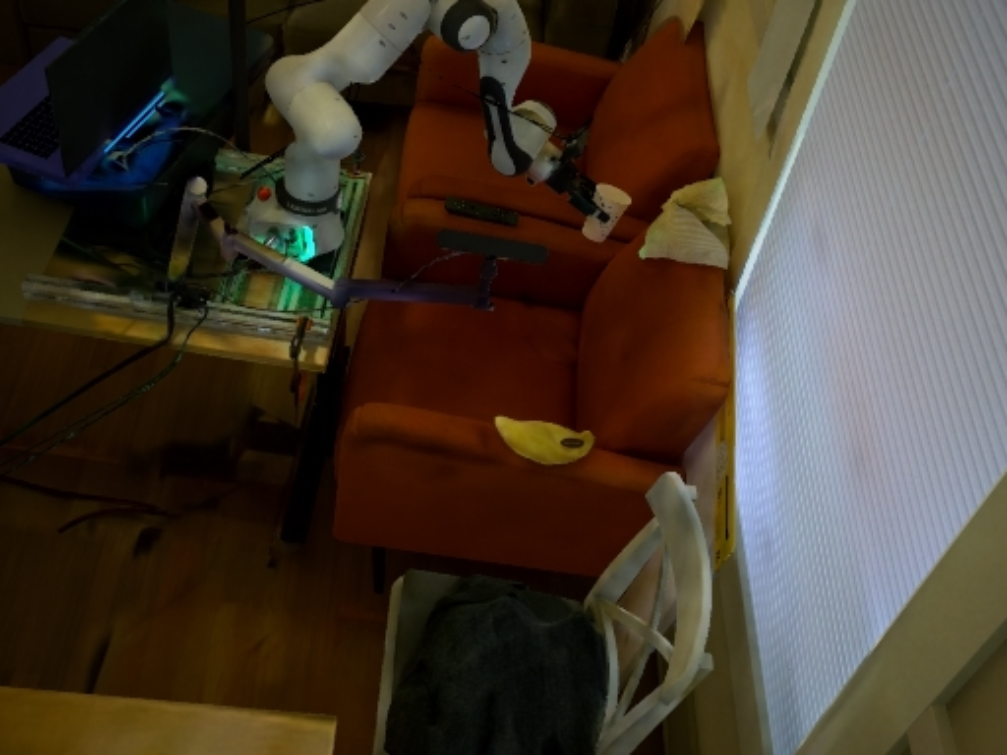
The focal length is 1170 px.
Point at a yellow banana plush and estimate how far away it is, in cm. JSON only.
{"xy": [518, 435], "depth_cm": 233.8}
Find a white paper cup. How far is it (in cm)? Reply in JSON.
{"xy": [591, 229], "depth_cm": 269.6}
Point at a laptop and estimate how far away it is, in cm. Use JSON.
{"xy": [122, 52], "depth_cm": 231.5}
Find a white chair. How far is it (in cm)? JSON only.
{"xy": [667, 490], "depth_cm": 206.3}
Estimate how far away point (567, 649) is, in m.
2.13
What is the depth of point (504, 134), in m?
2.45
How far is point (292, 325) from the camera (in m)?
2.35
